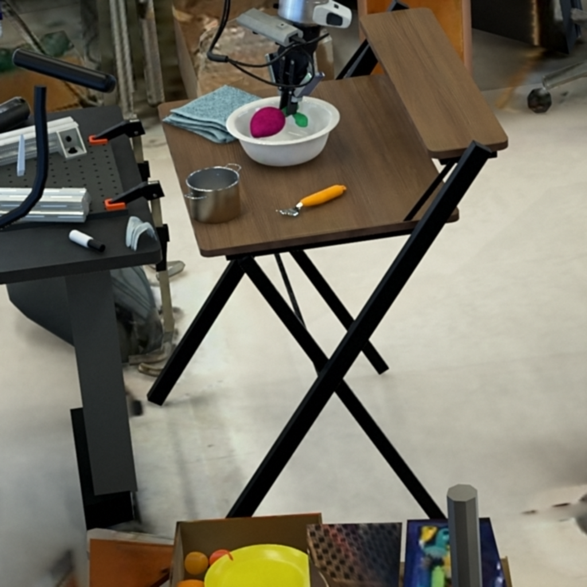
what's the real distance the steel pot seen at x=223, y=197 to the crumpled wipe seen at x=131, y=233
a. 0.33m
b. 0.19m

b

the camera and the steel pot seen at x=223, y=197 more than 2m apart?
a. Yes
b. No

a

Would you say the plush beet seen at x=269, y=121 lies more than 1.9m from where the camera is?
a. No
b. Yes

b

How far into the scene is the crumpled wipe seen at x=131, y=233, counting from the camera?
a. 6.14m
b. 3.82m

b

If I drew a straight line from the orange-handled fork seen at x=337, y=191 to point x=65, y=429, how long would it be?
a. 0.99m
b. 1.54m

a

